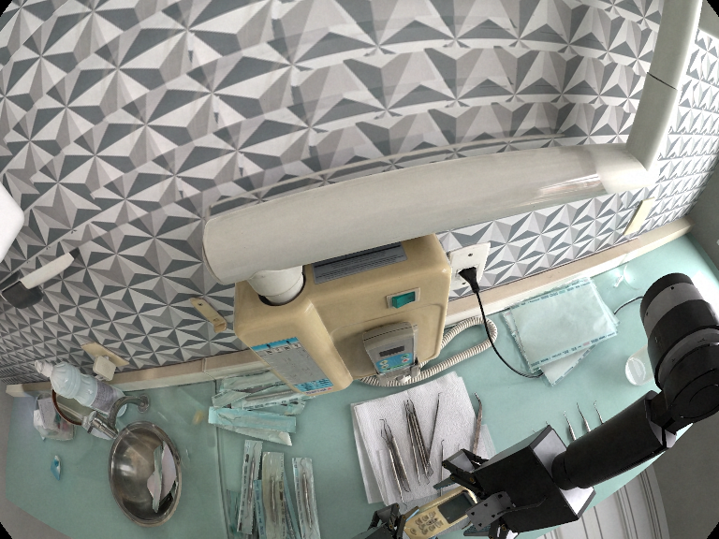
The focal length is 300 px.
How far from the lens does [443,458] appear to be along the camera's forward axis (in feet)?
1.543

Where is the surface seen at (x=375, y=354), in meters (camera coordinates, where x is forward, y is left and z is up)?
(0.376, -0.021, -0.108)

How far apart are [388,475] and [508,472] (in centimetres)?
33.2

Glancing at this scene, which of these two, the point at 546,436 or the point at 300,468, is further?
the point at 300,468

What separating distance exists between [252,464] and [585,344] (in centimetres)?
75.0

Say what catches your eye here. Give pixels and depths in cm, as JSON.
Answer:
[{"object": "grey handset", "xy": [398, 352], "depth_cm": 38.7}, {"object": "white paper towels", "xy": [453, 425], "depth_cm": 50.9}, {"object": "steel sink", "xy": [140, 449], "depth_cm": 59.9}, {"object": "pouch", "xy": [254, 448], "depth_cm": 53.0}]

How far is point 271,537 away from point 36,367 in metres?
0.628

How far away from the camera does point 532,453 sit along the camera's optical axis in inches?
7.61

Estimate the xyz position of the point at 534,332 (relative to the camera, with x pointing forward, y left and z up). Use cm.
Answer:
(57.0, -37.7, -13.6)

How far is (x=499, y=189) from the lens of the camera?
25.3cm

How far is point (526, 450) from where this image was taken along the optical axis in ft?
0.652

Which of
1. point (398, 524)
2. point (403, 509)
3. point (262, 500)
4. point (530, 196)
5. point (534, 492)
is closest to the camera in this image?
point (534, 492)

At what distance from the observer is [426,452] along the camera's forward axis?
0.483 meters

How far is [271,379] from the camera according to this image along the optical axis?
605mm

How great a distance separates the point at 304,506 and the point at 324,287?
1.495 ft

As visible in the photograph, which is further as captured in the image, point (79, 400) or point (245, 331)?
point (79, 400)

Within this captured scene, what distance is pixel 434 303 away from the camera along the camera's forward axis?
36.0 cm

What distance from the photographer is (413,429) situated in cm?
51.6
